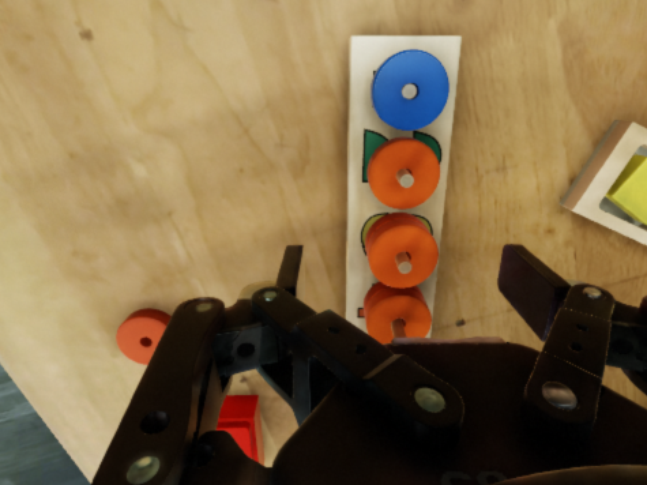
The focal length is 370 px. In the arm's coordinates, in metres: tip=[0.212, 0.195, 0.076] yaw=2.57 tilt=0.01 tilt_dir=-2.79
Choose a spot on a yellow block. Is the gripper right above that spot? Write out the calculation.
Yellow block: at (639, 177)
Going straight down, the gripper lands at: (388, 236)
Error right in the picture: about 0.138 m
Error up in the picture: about 0.024 m
Picture right, in the arm's axes = (cos(yaw), sin(yaw)) = (cos(2.57), sin(2.57)) = (-0.841, 0.541)
Picture up, in the arm's axes = (-sin(yaw), cos(yaw)) = (-0.541, -0.841)
Move = error right * picture right + error up * picture up = 0.138 * (-0.841, 0.541) + 0.024 * (-0.541, -0.841) = (-0.129, 0.054) m
Target = tip + move = (0.212, 0.195) + (-0.129, 0.054) = (0.083, 0.249) m
Distance to move = sqrt((-0.129)^2 + 0.054^2) = 0.140 m
Lined up (within 0.02 m)? 0.140 >= 0.02, so no
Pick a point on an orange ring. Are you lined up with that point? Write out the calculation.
Orange ring: at (424, 179)
Going straight down, the gripper lands at: (388, 236)
Error right in the picture: about 0.019 m
Error up in the picture: about 0.026 m
Picture right, in the arm's axes = (cos(yaw), sin(yaw)) = (cos(2.57), sin(2.57)) = (-0.841, 0.541)
Picture up, in the arm's axes = (-sin(yaw), cos(yaw)) = (-0.541, -0.841)
Move = error right * picture right + error up * picture up = 0.019 * (-0.841, 0.541) + 0.026 * (-0.541, -0.841) = (-0.030, -0.012) m
Target = tip + move = (0.212, 0.195) + (-0.030, -0.012) = (0.182, 0.183) m
Distance to move = sqrt((-0.030)^2 + (-0.012)^2) = 0.032 m
Lined up (within 0.02 m)? 0.032 >= 0.02, so no
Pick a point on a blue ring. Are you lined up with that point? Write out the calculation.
Blue ring: at (386, 108)
Going straight down, the gripper lands at: (388, 236)
Error right in the picture: about -0.003 m
Error up in the picture: about 0.061 m
Picture right, in the arm's axes = (cos(yaw), sin(yaw)) = (cos(2.57), sin(2.57)) = (-0.841, 0.541)
Picture up, in the arm's axes = (-sin(yaw), cos(yaw)) = (-0.541, -0.841)
Move = error right * picture right + error up * picture up = -0.003 * (-0.841, 0.541) + 0.061 * (-0.541, -0.841) = (-0.030, -0.053) m
Target = tip + move = (0.212, 0.195) + (-0.030, -0.053) = (0.182, 0.142) m
Distance to move = sqrt((-0.030)^2 + (-0.053)^2) = 0.061 m
Lined up (within 0.02 m)? 0.061 >= 0.02, so no
